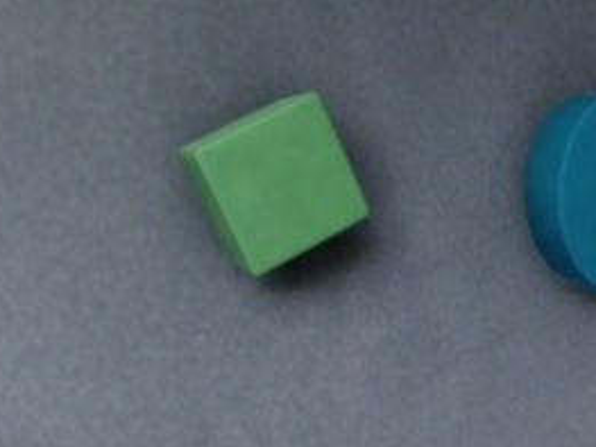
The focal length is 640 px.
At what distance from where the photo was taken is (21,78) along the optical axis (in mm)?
119

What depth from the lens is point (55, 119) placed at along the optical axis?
122 mm

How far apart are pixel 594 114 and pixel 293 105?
8.3 centimetres

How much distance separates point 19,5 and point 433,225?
10.7cm

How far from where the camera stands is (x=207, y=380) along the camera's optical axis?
0.139m

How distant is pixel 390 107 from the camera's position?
0.147m

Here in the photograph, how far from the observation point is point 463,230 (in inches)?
6.21

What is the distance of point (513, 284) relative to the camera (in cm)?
16.5

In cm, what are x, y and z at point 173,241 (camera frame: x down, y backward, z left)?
(0.4, -13.3, 2.6)

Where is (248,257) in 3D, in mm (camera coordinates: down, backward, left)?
(6, -118, 9)

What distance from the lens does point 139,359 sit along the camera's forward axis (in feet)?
0.438

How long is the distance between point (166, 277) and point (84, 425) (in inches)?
1.50

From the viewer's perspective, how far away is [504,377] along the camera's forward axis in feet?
0.552

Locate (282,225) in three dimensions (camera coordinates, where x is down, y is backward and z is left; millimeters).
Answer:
(0, -119, 3)

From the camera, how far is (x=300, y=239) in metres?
0.121

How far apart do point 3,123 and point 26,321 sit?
42mm
